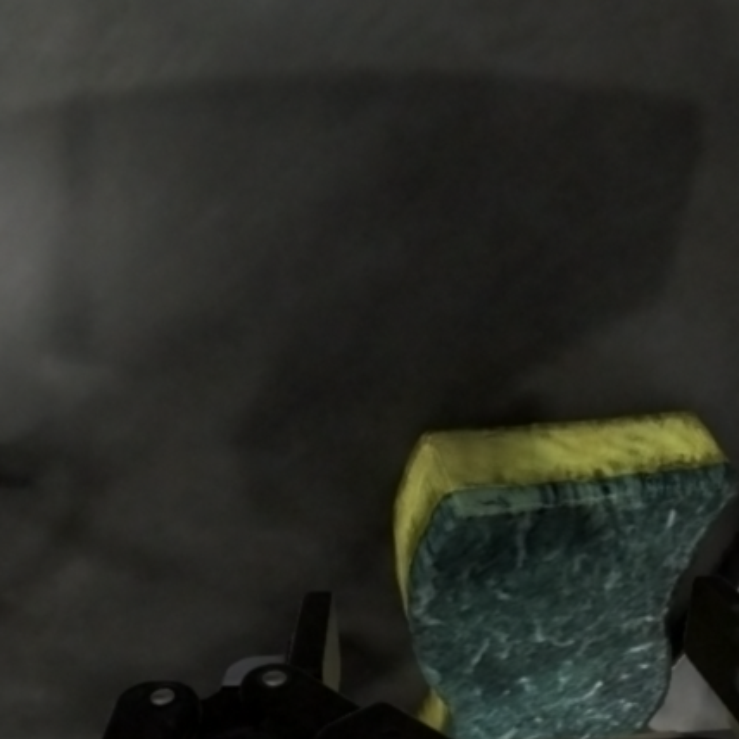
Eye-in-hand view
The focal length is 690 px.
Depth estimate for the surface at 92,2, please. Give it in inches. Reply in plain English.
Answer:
About 3.8 in.
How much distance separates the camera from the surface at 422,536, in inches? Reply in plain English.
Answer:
Estimated at 5.2 in.
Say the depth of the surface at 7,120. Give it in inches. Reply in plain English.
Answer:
I'd say 4.0 in.
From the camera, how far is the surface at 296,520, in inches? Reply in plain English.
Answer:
About 6.0 in.
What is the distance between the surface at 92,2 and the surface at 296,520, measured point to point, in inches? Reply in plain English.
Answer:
4.5 in
